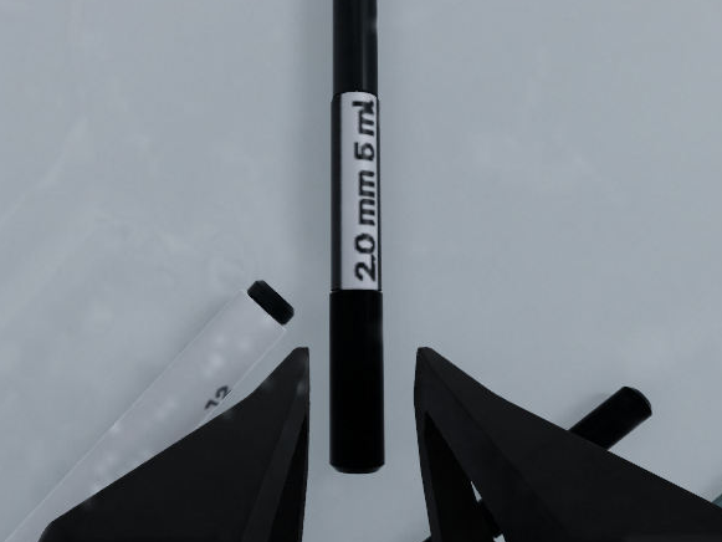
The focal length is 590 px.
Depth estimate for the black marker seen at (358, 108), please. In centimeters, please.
14.4 cm.
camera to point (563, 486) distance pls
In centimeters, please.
Around 6.4 cm.
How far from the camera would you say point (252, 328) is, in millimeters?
I'd say 133 mm.
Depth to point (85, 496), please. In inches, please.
5.0 in or so.
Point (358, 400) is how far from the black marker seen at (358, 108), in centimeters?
Around 7.0 cm, point to point.
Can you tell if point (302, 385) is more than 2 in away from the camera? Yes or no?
yes
